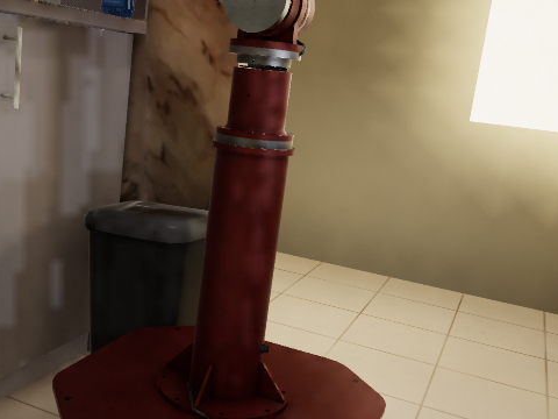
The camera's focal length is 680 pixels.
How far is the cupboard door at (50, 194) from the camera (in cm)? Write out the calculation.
Actual size ≈ 78.7 cm
Edge pixels: (45, 354), (57, 22)
Size in the image = √((57 - 45)² + (354 - 22)²) = 332 px
Depth = focal length × actual size / size in the image = 680 × 78.7 / 332 = 161.2 cm
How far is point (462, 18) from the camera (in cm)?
276.4
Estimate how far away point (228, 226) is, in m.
1.162
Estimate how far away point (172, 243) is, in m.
1.508
